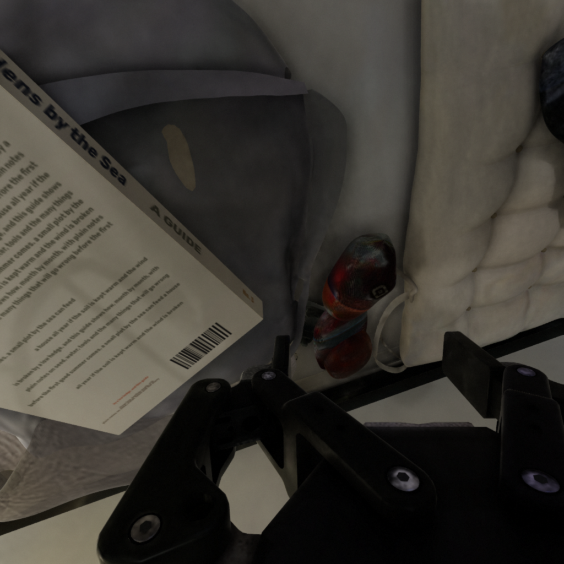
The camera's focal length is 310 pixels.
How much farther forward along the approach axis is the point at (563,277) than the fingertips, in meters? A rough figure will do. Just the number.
0.22

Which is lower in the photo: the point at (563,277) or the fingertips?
the fingertips

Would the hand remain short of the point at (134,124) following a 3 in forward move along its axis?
no

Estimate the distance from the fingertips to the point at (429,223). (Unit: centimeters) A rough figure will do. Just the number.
19

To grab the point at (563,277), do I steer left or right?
right

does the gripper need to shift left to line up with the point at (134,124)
yes

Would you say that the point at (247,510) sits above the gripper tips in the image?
no

